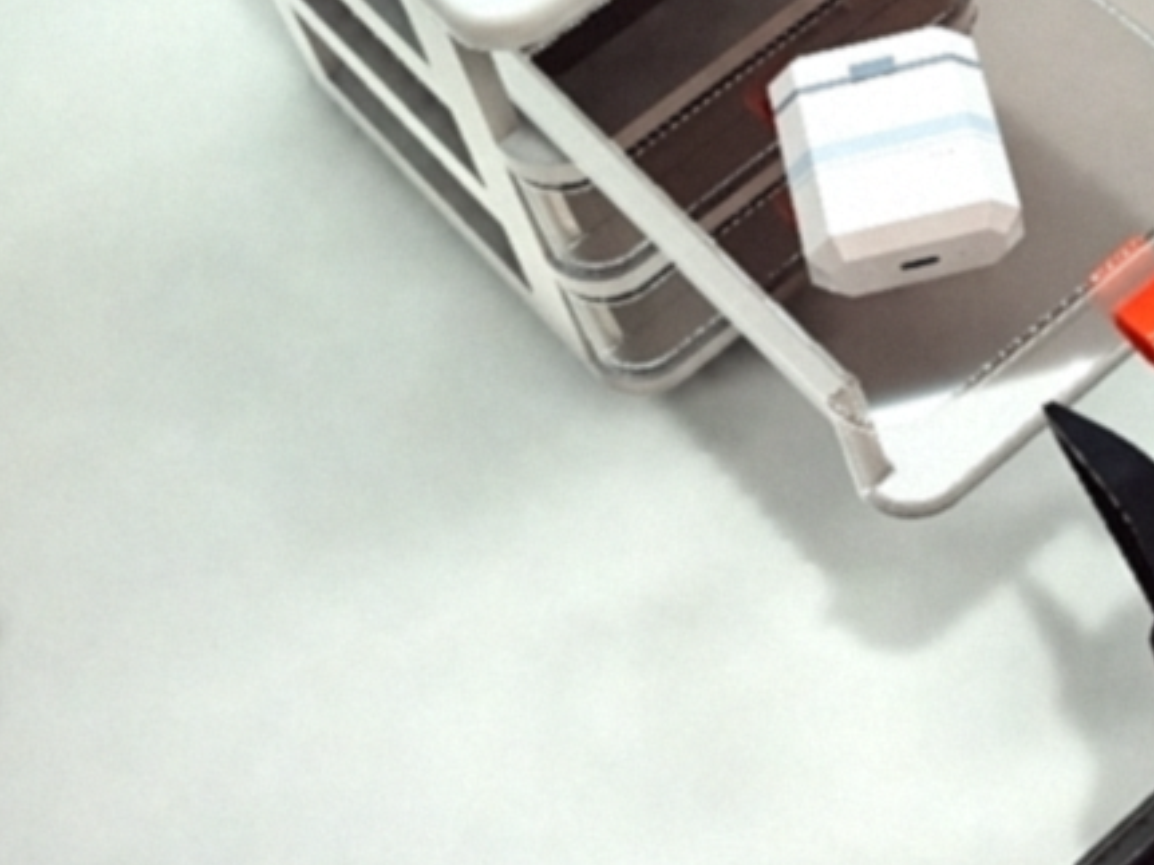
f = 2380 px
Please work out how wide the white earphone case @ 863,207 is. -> Width-wise, the white earphone case @ 863,207 comes in at 4.5 centimetres.
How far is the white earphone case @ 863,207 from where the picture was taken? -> Seen from the camera, the white earphone case @ 863,207 lies at a depth of 48.7 centimetres.
